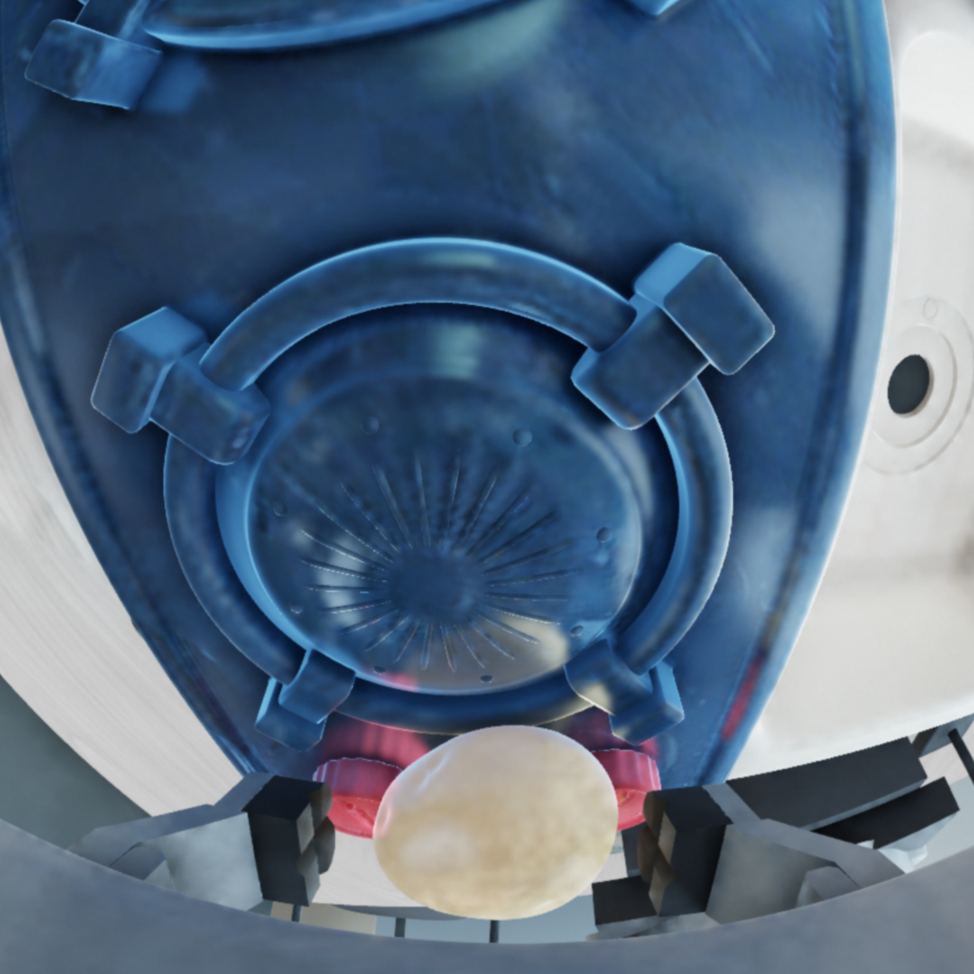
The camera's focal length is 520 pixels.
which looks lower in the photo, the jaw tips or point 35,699 The jaw tips.
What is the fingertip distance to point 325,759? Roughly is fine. 4cm.
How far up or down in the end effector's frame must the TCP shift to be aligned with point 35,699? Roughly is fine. Down by 8cm.
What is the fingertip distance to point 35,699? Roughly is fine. 43cm.
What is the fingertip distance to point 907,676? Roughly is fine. 13cm.
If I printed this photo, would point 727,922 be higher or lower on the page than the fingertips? Lower.
